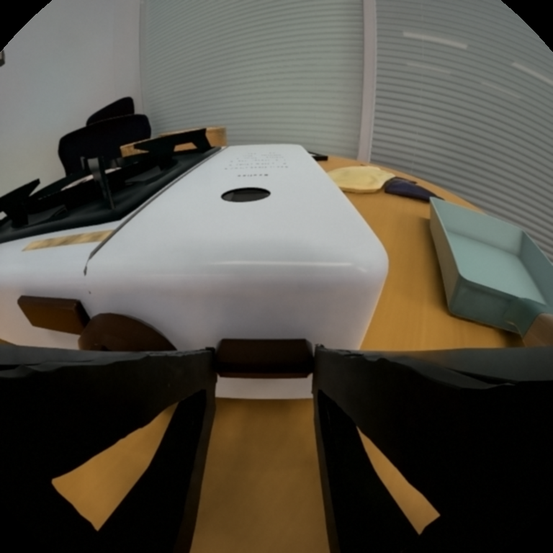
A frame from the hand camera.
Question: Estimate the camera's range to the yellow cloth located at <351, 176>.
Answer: Somewhere near 39.7 centimetres.

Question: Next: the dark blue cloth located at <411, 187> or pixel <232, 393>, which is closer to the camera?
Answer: Pixel <232, 393> is nearer.

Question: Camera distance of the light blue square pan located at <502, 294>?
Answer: About 11.6 centimetres.

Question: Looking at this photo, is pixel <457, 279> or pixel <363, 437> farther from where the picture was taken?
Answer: Pixel <457, 279> is farther.

